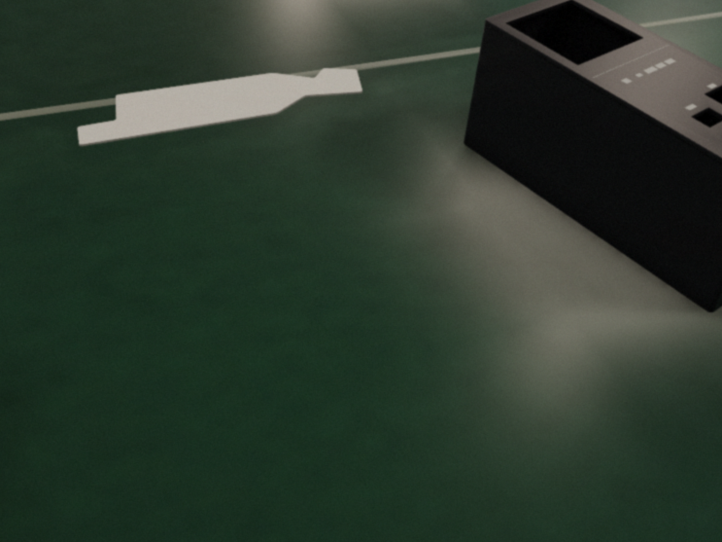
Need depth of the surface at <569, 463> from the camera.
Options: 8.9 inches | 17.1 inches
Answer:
8.9 inches
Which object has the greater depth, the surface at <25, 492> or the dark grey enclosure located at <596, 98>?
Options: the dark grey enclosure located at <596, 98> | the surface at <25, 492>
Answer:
the dark grey enclosure located at <596, 98>
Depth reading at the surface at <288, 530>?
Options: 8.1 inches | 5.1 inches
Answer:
8.1 inches
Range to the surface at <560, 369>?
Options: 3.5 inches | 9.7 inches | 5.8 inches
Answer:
9.7 inches
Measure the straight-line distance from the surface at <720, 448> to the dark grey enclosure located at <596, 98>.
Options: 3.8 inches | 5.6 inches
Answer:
3.8 inches
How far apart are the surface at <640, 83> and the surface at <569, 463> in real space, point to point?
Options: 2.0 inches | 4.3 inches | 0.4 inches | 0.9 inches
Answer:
4.3 inches
